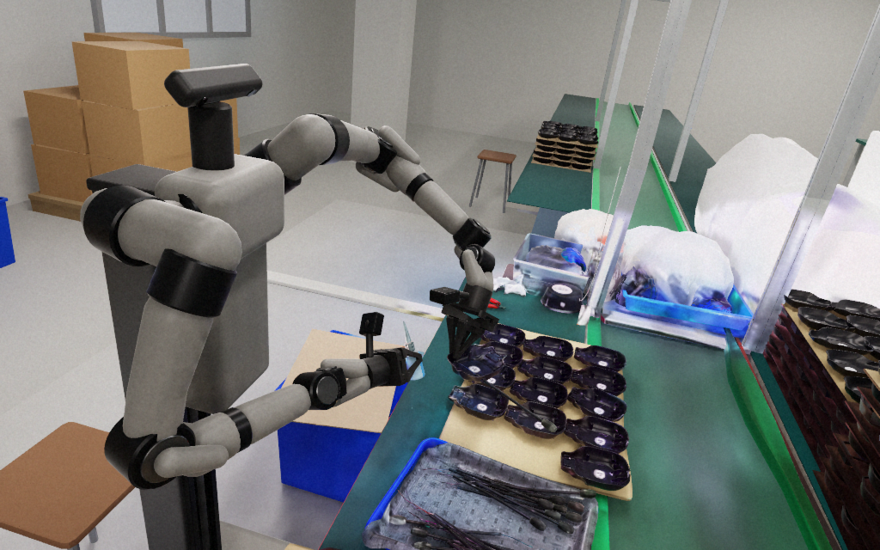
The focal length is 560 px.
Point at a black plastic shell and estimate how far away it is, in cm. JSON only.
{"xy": [598, 464], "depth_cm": 108.0}
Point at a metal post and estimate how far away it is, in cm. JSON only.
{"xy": [675, 29], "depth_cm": 132.9}
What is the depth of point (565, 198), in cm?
278.3
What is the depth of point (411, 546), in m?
0.85
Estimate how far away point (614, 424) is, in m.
1.17
